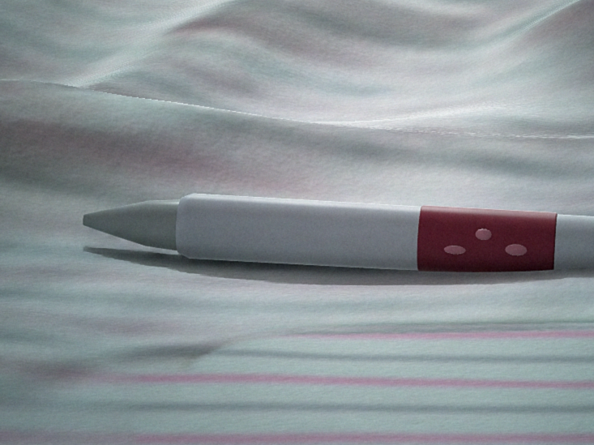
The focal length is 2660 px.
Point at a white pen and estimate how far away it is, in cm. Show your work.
Position in the image: (349, 236)
Opposite edges: (455, 272), (458, 206)
Span in the image = √((458 − 455)² + (272 − 206)²) = 66 px
Real span ≈ 1.2 cm
Distance = focal length × real span / span in the image = 2660 × 1.2 / 66 = 48.4 cm
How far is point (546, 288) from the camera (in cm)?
45.6
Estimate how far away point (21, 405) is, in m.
0.383
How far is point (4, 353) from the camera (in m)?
0.403
